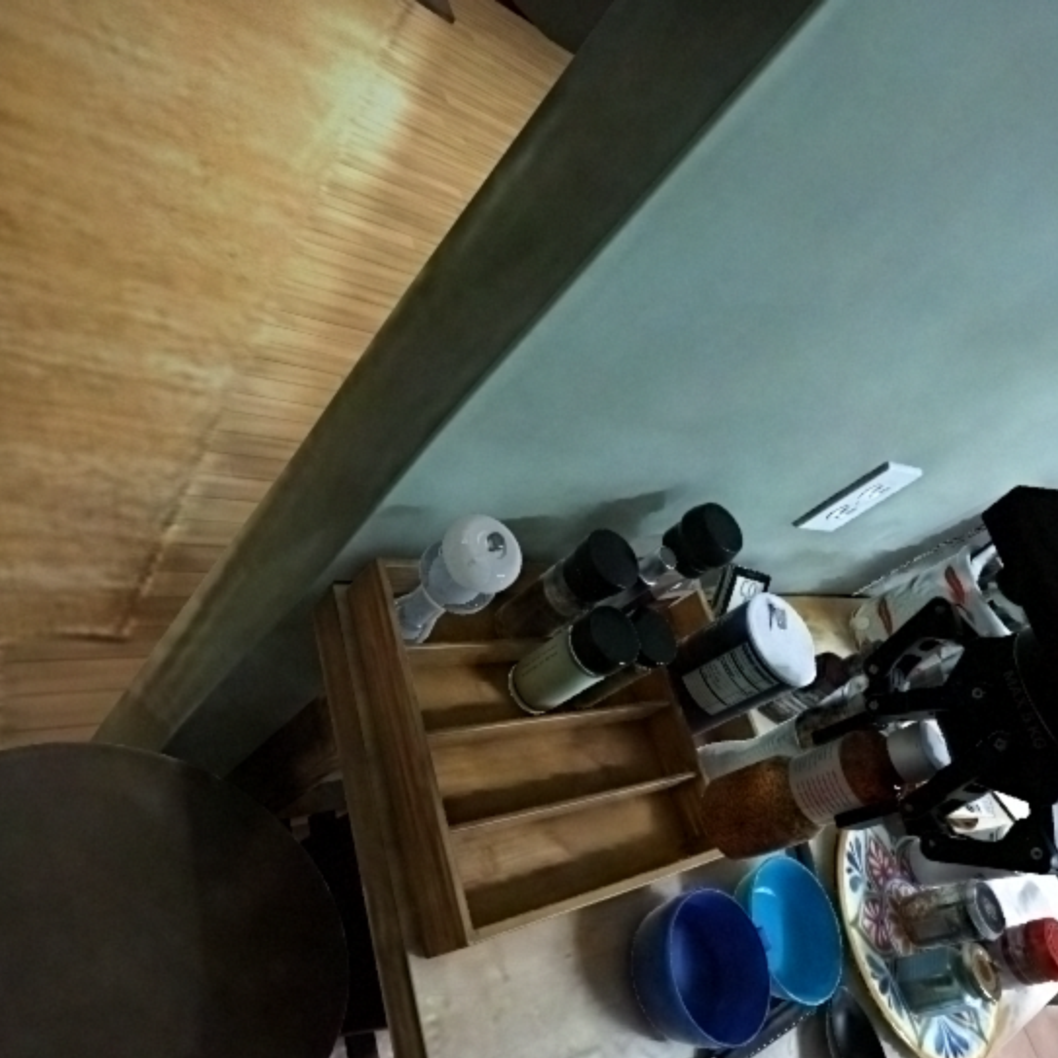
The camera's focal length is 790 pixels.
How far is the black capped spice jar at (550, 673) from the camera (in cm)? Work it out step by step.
Actual size: about 4.5 cm
Edge pixels: (535, 651), (567, 699)
Size in pixels = sqrt((567 - 535)^2 + (699 - 651)^2) = 58 px
Distance = focal length * actual size / size in pixels = 790 * 4.5 / 58 = 61.3 cm
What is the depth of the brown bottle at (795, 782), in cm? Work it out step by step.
Actual size: about 4.7 cm
Edge pixels: (785, 754), (816, 835)
Size in pixels = sqrt((816 - 785)^2 + (835 - 754)^2) = 87 px
Distance = focal length * actual size / size in pixels = 790 * 4.7 / 87 = 42.7 cm
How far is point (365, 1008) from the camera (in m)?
0.811
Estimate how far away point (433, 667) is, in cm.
60.7
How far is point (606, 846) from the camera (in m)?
0.628
